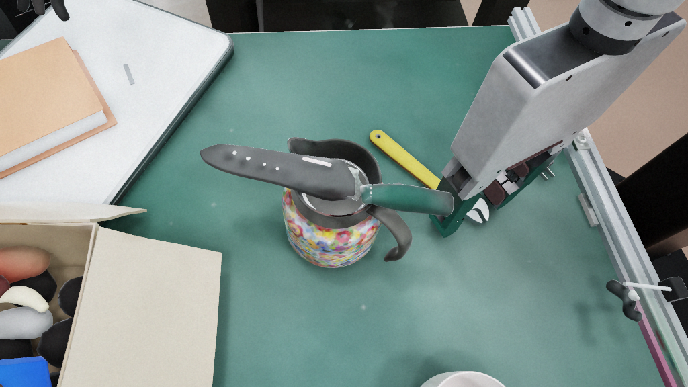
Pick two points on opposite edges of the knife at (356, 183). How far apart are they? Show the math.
Physical size ≈ 24.6 cm
Edge pixels: (203, 161), (453, 197)
Apparent size = √((453 − 203)² + (197 − 161)²) = 253 px
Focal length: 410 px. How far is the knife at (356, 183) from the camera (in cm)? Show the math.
Distance from the camera = focal length × physical size / apparent size = 410 × 24.6 / 253 = 39.9 cm
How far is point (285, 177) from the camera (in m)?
0.405
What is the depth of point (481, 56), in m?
0.697
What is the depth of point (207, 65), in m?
0.611
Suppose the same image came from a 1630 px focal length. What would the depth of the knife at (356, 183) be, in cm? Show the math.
Distance from the camera = focal length × physical size / apparent size = 1630 × 24.6 / 253 = 158.5 cm
